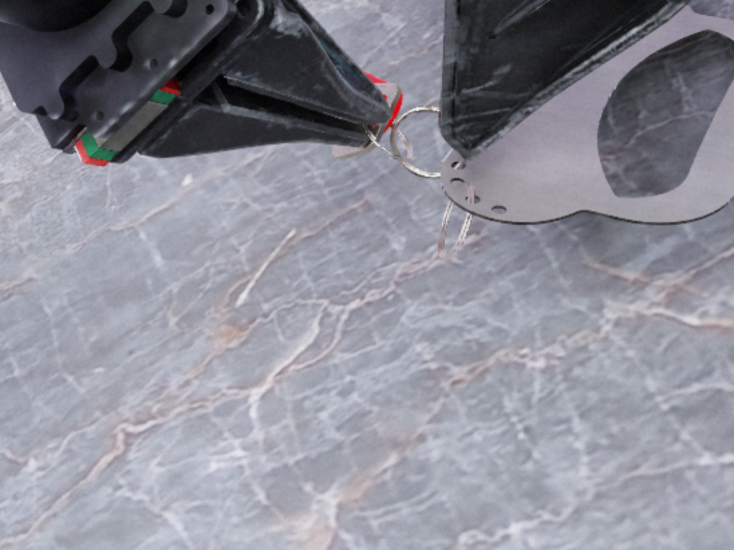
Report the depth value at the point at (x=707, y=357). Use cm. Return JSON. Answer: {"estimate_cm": 44.5}
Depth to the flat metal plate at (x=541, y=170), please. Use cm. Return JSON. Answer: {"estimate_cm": 44.0}
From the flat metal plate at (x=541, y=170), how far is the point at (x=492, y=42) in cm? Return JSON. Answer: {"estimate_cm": 4.5}
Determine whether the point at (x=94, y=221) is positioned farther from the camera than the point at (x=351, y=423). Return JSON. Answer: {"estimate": true}
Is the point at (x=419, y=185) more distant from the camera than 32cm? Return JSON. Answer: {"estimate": true}
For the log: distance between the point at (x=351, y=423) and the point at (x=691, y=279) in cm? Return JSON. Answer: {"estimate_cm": 11.1}
